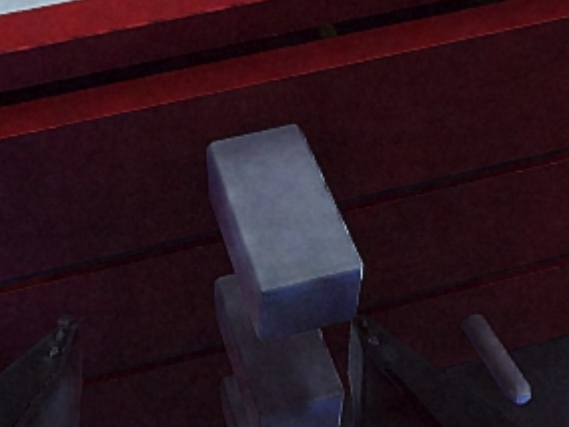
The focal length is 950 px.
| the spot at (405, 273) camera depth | 17.7 centimeters. |
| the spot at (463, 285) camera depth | 18.9 centimeters. |
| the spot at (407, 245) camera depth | 17.0 centimeters. |
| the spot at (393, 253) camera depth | 17.1 centimeters. |
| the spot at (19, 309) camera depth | 14.9 centimeters. |
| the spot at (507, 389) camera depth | 18.4 centimeters. |
